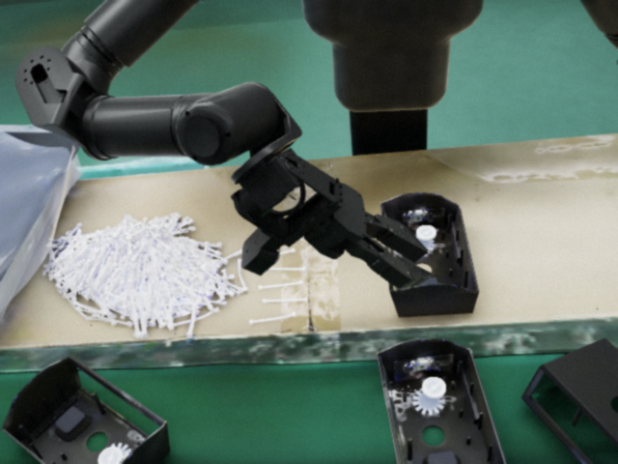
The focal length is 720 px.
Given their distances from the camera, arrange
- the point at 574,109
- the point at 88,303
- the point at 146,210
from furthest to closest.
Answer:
1. the point at 574,109
2. the point at 146,210
3. the point at 88,303

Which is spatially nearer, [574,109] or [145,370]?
[145,370]

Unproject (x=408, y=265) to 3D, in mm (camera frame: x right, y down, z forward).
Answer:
(131, 44, 943)

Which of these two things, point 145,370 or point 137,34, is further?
point 145,370

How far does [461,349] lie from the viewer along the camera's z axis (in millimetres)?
966

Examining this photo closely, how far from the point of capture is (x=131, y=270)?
3.683ft

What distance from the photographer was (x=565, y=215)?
1191 mm

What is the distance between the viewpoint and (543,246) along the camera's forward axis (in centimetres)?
114.5

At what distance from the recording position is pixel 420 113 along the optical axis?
137.1cm

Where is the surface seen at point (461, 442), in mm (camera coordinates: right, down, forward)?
(194, 268, 920)

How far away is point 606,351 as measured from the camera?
92.3cm

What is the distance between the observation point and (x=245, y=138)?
2.696 ft

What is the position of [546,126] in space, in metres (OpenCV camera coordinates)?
(0.847, -0.378, 2.577)

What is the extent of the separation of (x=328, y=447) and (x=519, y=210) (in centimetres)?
53.0

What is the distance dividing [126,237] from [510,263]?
1.980 feet

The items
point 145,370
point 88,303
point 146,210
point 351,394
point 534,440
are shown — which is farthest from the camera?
point 146,210

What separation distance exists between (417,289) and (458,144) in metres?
1.627

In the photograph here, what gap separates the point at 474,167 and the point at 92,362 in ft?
2.396

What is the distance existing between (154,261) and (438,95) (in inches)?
20.39

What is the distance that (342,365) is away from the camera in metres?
1.028

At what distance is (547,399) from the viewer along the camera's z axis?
0.956 meters

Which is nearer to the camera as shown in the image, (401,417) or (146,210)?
(401,417)

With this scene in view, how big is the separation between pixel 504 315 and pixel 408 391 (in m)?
0.190
